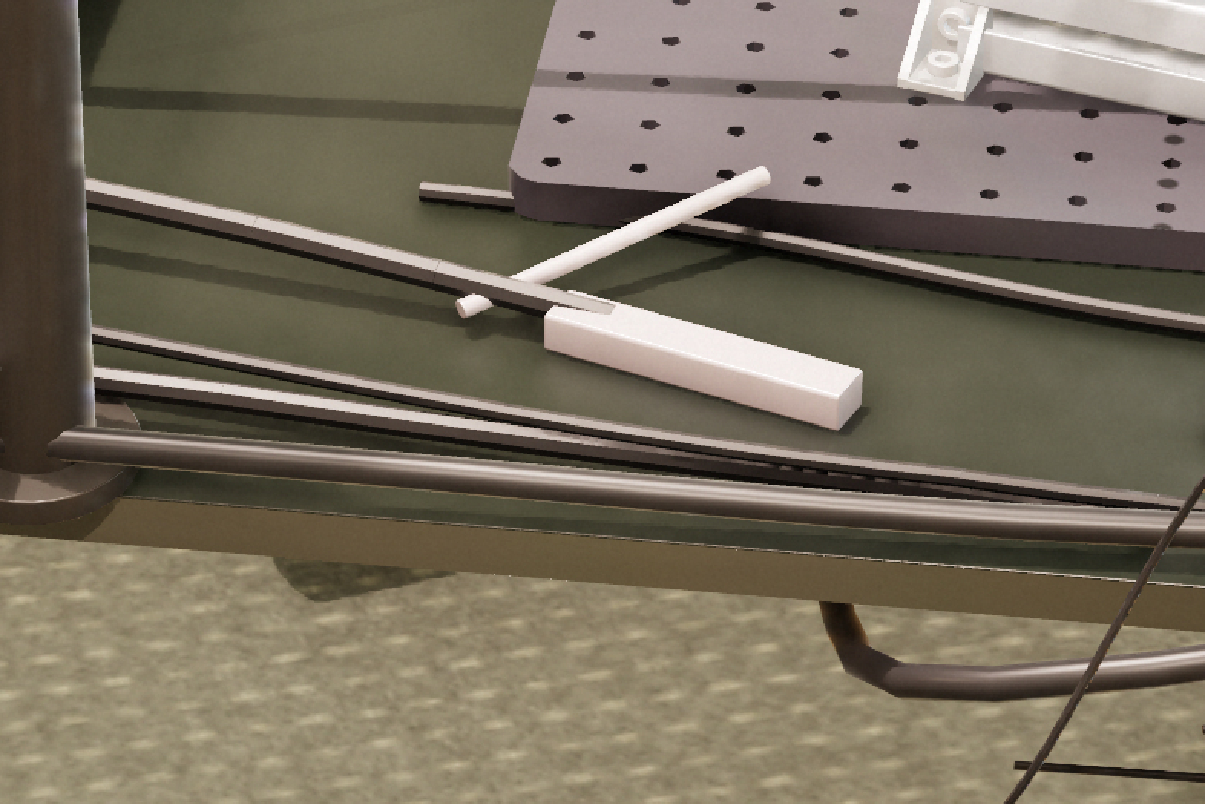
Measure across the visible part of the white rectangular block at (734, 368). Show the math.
Physical size ≈ 9.4 cm
Endpoints: (545, 316), (861, 403)
Apparent size = √((861 − 545)² + (403 − 316)²) = 328 px
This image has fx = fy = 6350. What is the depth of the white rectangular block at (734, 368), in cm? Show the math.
Distance from the camera = focal length × physical size / apparent size = 6350 × 9.4 / 328 = 182.0 cm
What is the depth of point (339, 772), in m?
2.864
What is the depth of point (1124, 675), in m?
1.683
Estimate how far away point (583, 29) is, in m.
1.916
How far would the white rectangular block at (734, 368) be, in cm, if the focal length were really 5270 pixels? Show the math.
Distance from the camera = focal length × physical size / apparent size = 5270 × 9.4 / 328 = 151.0 cm
